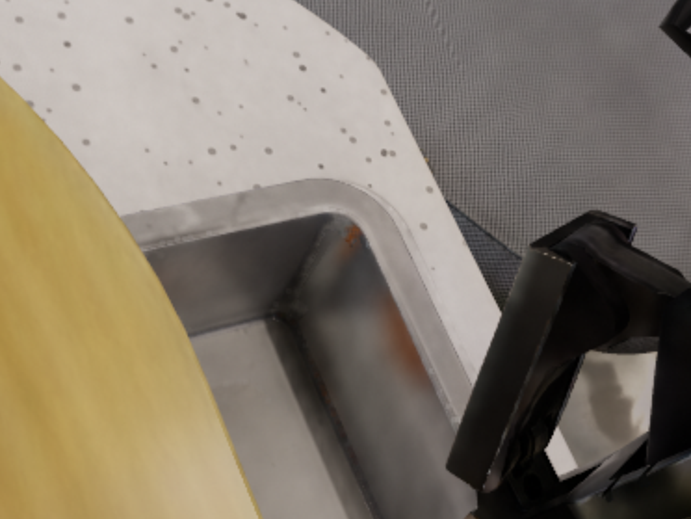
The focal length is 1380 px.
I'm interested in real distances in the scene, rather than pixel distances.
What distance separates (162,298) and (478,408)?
114 millimetres

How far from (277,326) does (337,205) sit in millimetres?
70

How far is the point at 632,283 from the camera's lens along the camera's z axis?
10.56 inches

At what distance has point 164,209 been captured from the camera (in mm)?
490

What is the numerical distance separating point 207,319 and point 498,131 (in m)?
0.230

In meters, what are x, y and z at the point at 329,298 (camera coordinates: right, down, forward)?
(-0.006, 0.015, 0.539)

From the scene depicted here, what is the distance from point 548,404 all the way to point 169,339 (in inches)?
5.14

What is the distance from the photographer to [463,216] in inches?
26.36

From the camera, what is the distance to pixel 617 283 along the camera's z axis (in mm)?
270

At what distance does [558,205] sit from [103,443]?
54.4 centimetres

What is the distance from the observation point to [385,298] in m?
0.508

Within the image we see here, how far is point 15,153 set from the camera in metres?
0.192

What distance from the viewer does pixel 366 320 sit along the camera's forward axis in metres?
0.520

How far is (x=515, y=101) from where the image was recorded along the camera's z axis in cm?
72.0

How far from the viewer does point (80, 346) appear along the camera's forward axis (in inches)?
7.15

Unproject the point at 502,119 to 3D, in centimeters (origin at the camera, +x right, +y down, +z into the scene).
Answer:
(8.1, -7.1, 71.0)

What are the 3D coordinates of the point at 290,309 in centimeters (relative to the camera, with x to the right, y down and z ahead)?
(-2.2, 2.0, 55.9)

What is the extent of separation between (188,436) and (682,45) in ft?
0.382
